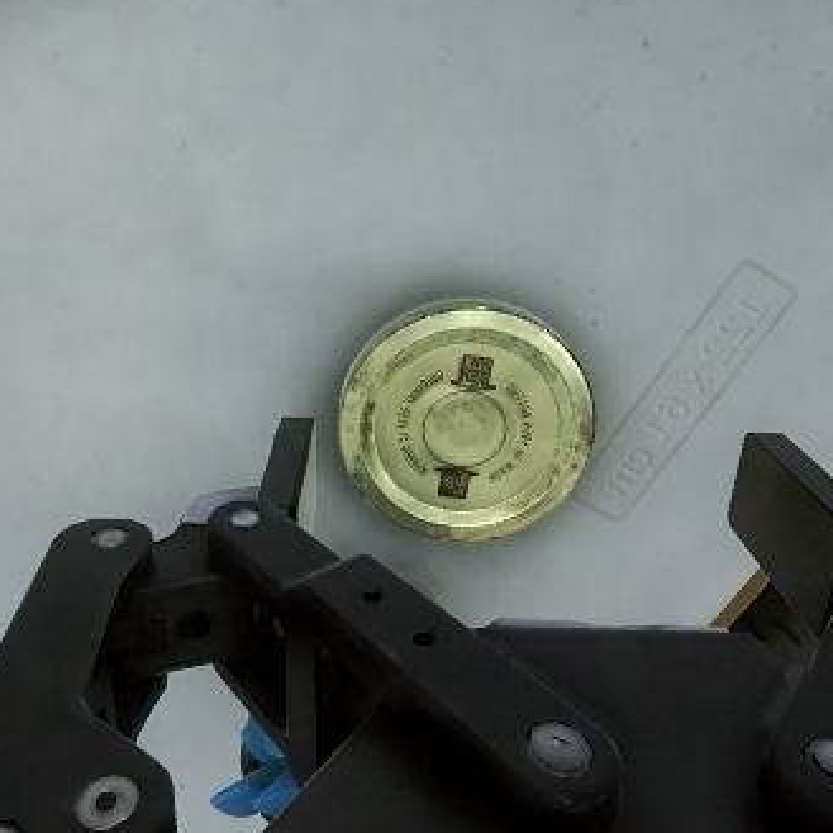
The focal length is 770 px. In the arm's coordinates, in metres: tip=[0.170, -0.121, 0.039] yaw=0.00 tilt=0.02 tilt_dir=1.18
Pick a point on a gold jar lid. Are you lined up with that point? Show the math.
Gold jar lid: pixel (459, 449)
Spot straight below the gripper: (498, 397)
Offset right in the picture: about -0.008 m
Offset up in the picture: about -0.015 m
Picture right, in the arm's axes = (cos(yaw), sin(yaw)) = (cos(0.00), sin(0.00)) = (1.000, 0.000)
Picture up, in the arm's axes = (-sin(yaw), cos(yaw)) = (0.000, 1.000)
Move = offset right * picture right + offset up * picture up = -0.008 * (1.000, 0.000) + (-0.015) * (0.000, 1.000) = (-0.008, -0.015) m
Goal = tip + move = (0.170, -0.121) + (-0.008, -0.015) = (0.162, -0.136) m
Length of the move = sqrt((-0.008)^2 + (-0.015)^2) = 0.017 m
Lined up (within 0.02 m)? 0.017 < 0.02, so yes
